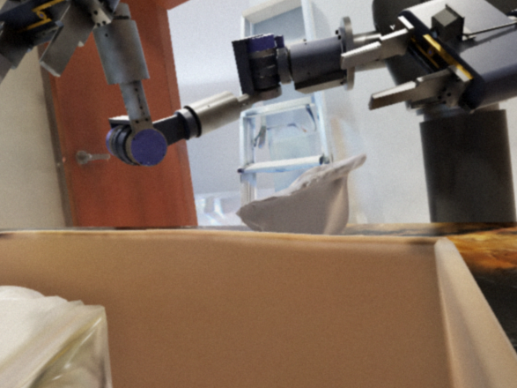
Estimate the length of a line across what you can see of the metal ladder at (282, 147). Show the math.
Actual span ≈ 38.0 cm
Edge pixels: (239, 156), (331, 139)
Apparent span = √((331 - 239)² + (156 - 139)²) = 94 px
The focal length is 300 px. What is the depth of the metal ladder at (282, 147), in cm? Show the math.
Distance from the camera = focal length × actual span / apparent span = 300 × 38.0 / 94 = 121.3 cm
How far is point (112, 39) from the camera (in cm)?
47.3
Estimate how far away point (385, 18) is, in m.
0.64
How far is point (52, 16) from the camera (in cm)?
33.5
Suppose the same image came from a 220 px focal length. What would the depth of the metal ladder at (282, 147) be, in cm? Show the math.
Distance from the camera = focal length × actual span / apparent span = 220 × 38.0 / 94 = 88.9 cm
